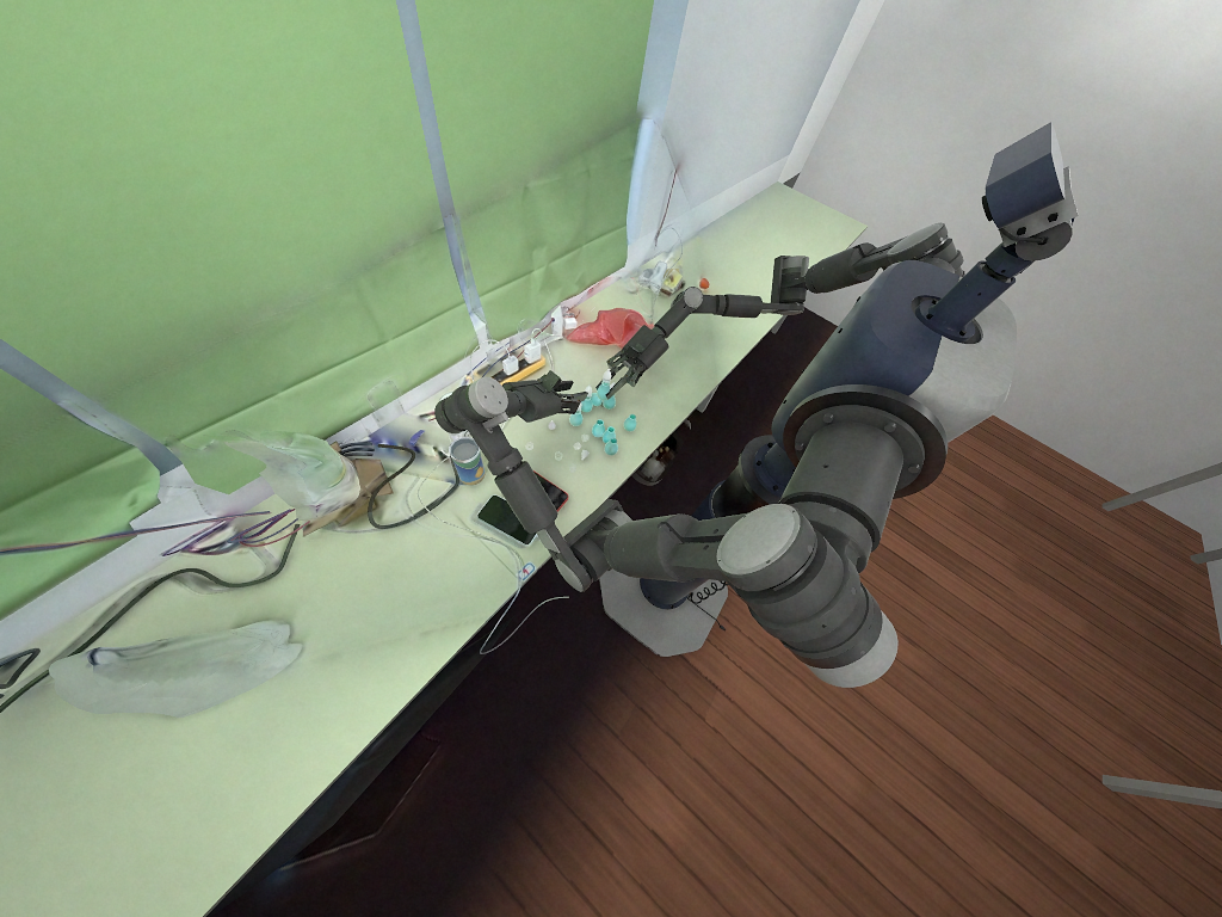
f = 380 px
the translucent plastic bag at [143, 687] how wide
~5.2 inches
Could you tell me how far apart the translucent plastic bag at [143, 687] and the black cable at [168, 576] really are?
~8.4 inches
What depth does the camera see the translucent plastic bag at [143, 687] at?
~24.2 inches
